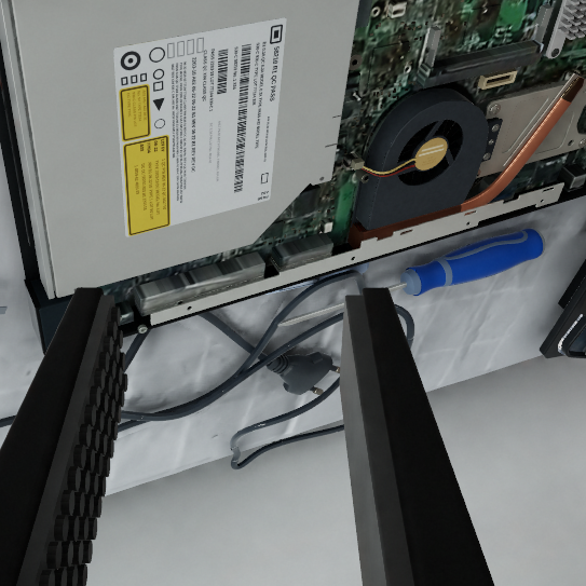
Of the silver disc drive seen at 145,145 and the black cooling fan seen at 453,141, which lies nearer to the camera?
The silver disc drive
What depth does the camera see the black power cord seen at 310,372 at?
Around 48.0 cm
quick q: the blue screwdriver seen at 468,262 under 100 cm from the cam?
Yep
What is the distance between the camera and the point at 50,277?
Around 32.7 cm
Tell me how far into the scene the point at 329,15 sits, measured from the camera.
Around 30.4 cm
